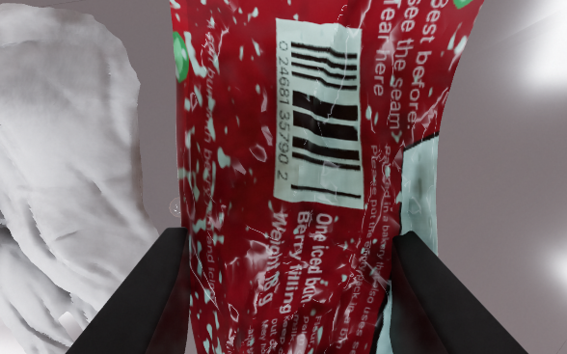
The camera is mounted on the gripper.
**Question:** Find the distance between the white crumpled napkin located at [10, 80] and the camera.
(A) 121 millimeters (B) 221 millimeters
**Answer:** A

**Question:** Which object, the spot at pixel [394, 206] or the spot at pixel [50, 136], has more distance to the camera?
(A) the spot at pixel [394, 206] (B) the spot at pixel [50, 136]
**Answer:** B

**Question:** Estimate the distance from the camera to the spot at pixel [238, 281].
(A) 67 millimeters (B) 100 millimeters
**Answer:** B

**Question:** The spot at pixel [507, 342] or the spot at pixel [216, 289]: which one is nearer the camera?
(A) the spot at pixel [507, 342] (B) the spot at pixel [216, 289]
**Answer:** A

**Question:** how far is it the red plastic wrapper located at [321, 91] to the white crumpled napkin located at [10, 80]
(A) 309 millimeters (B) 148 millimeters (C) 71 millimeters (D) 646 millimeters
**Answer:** C

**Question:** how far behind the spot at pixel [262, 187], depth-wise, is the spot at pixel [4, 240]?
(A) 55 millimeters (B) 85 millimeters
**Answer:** A

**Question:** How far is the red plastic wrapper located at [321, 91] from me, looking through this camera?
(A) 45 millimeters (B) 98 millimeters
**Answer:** B

